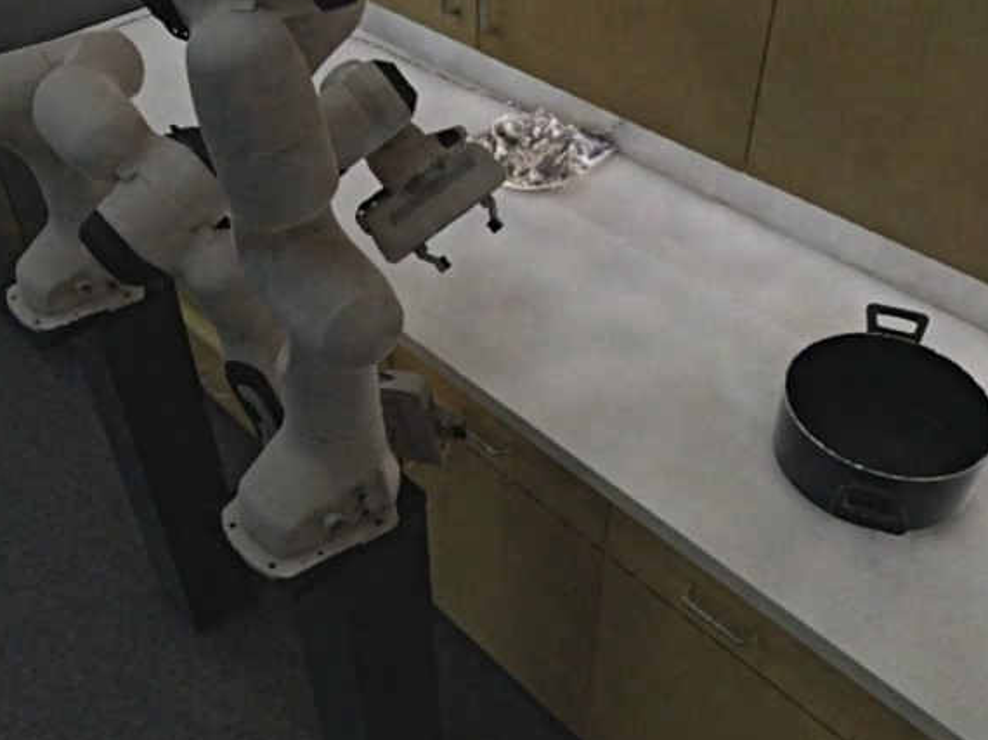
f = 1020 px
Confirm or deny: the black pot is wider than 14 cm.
Yes.
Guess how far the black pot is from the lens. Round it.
Roughly 136 cm.
